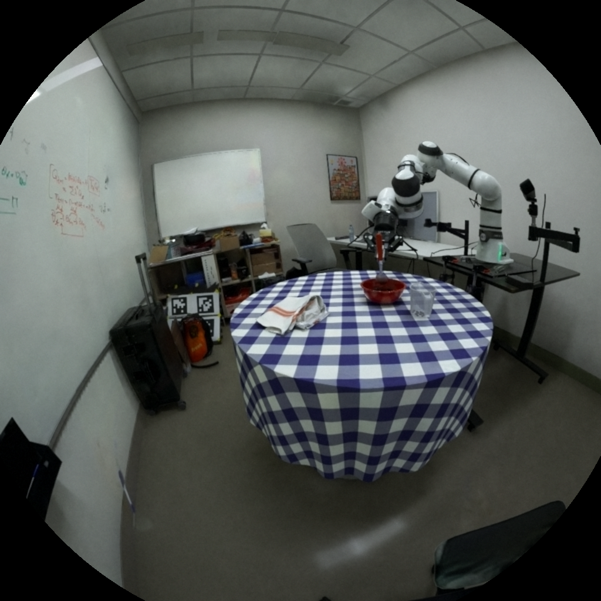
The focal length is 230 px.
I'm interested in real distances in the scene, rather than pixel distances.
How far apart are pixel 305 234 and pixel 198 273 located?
116.4cm

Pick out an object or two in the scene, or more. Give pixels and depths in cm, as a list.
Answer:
- black suitcase (155,363): 112.0 cm
- white towel (293,310): 68.1 cm
- red bowl (399,291): 71.2 cm
- clear jug (422,297): 59.4 cm
- desk chair (310,237): 238.5 cm
- orange bag (198,334): 172.2 cm

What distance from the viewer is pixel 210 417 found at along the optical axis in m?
1.219

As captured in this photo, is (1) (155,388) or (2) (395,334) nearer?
(2) (395,334)

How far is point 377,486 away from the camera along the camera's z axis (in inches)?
29.09

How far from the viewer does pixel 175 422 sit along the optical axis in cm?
115.2

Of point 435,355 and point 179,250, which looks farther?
point 179,250

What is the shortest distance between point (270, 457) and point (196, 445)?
419 mm

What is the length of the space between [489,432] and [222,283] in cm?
249.9

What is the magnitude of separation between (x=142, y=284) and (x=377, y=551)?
5.433 ft

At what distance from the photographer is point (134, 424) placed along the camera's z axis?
988 mm

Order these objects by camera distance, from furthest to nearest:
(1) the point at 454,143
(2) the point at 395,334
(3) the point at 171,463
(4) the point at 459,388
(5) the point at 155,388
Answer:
(1) the point at 454,143, (5) the point at 155,388, (3) the point at 171,463, (2) the point at 395,334, (4) the point at 459,388

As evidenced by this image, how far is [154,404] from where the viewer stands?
1.164 metres

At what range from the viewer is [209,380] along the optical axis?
1561mm

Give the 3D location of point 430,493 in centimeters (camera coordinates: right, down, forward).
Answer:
(55.1, 82.0, 63.5)

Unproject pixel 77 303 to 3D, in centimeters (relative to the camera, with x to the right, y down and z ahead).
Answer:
(-102.4, 1.2, 72.0)

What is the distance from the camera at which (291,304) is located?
0.725 metres

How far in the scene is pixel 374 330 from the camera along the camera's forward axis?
59.2 centimetres
